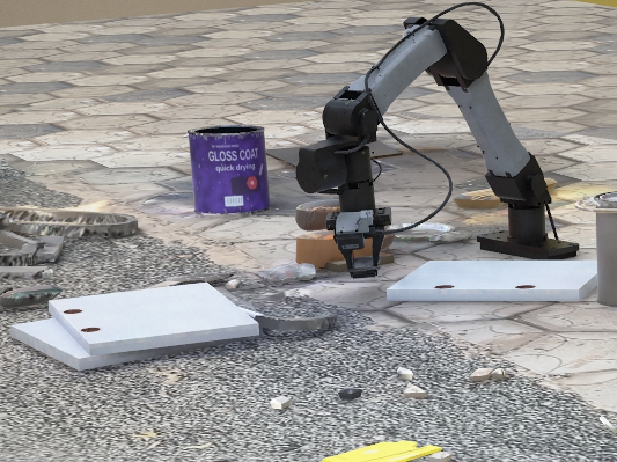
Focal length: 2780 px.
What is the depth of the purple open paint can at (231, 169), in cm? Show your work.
True size ≈ 14.0 cm
Endpoints: (192, 173), (267, 167)
Size in the image = √((267 - 192)² + (173 - 167)²) = 75 px
Depth = focal length × true size / size in the image = 2780 × 14.0 / 75 = 518.9 cm
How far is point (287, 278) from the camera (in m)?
4.530
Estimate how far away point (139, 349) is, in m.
4.029
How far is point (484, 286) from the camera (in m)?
4.323
